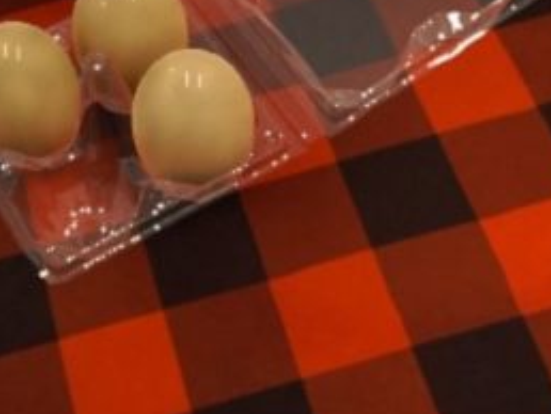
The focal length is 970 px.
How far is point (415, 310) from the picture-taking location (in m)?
0.36

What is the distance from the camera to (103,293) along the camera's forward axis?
36.0 centimetres

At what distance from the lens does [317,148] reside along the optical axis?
39.3 centimetres

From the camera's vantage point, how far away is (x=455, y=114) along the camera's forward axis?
0.40 meters

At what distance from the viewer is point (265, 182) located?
38.5 centimetres

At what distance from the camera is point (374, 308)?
0.36m

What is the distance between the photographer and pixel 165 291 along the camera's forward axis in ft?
1.18

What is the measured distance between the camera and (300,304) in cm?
35.8

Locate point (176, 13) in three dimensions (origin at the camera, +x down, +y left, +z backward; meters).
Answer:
(-0.071, 0.037, -0.360)

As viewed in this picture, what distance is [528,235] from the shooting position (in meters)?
0.37
